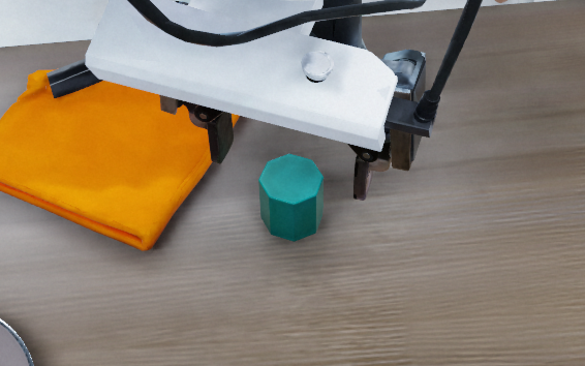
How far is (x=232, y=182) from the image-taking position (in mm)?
678

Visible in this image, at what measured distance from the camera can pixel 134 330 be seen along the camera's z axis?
610 millimetres

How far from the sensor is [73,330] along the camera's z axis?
0.611 metres

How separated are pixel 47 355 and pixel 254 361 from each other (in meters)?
0.124

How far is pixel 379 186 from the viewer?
2.212ft

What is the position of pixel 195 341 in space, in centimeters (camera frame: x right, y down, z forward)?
(-5.8, 9.5, 60.5)

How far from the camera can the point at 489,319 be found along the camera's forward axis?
61.2 cm

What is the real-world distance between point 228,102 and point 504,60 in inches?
14.74

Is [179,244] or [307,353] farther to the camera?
[179,244]

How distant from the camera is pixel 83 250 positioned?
0.646m

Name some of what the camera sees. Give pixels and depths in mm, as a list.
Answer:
- green octagonal cylinder [304,210]: 625 mm

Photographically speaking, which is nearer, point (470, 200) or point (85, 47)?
point (470, 200)

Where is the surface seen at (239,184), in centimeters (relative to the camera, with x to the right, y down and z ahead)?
(-3.6, 0.1, 67.7)

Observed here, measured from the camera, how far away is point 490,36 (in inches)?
29.88

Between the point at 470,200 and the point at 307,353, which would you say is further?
the point at 470,200

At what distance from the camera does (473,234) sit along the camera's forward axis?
0.650m

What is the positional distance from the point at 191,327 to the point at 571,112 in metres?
0.308

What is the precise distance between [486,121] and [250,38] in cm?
37.3
